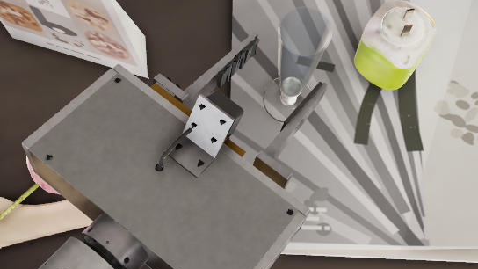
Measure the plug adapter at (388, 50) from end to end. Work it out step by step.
Physical size: about 7.9 cm
Edges: (369, 80), (417, 6)
Size in the image = sqrt((417 - 369)^2 + (80 - 6)^2) = 88 px
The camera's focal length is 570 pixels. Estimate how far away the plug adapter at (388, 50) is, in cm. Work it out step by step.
Distance from the camera = focal length * physical size / size in the image = 570 * 7.9 / 88 = 51.2 cm
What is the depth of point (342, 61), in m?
0.545
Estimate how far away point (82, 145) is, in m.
0.356
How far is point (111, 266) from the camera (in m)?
0.327
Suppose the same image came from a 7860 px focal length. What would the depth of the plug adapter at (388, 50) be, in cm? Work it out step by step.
Distance from the camera = focal length * physical size / size in the image = 7860 * 7.9 / 88 = 705.6 cm
